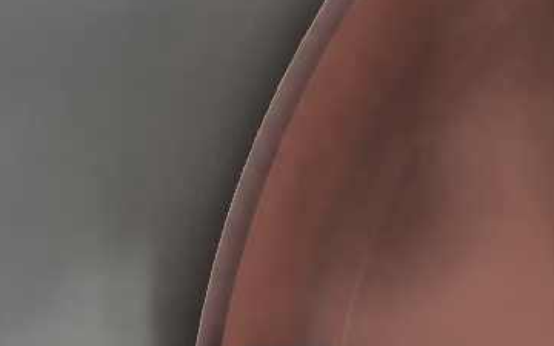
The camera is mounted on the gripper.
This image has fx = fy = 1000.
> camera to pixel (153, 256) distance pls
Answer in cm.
~12.3 cm
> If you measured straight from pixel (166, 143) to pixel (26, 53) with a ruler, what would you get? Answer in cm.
~2.0 cm
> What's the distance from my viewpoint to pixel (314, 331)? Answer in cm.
~11.9 cm
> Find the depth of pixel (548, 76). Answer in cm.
~12.8 cm
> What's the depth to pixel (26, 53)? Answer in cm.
~12.1 cm
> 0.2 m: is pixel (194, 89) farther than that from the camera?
no
